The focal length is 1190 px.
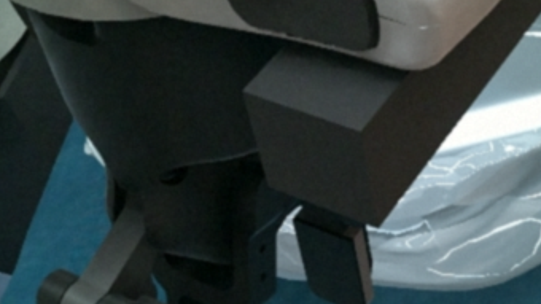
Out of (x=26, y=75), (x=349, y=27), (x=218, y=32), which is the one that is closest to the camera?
(x=349, y=27)

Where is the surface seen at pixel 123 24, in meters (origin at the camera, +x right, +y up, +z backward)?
(-0.029, 0.025, -0.241)

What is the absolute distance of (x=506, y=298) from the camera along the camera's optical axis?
1.864ft

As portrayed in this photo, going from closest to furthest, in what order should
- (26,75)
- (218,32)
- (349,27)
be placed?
(349,27)
(218,32)
(26,75)

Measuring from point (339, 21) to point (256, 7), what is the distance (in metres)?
0.017

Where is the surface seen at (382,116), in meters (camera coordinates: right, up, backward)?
(0.019, 0.006, -0.205)

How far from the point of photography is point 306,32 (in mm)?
210

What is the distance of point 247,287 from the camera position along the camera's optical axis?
307 millimetres

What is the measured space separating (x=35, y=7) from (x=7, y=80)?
29.85 inches

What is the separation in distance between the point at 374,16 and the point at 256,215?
4.13 inches

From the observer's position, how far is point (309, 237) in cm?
37.4

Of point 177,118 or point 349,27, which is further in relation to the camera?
point 177,118

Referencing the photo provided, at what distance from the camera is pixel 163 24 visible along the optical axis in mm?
239

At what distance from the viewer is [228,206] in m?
0.298

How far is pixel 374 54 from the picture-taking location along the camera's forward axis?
0.206m

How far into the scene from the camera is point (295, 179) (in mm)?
222

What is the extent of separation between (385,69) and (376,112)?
0.036 ft

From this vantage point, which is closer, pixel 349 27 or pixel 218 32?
pixel 349 27

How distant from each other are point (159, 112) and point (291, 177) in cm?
4.6

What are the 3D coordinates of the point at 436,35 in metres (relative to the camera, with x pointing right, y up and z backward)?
(0.027, 0.019, -0.195)

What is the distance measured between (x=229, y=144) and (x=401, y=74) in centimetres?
6.5

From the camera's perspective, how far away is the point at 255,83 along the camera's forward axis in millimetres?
213

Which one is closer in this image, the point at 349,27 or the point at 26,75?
the point at 349,27
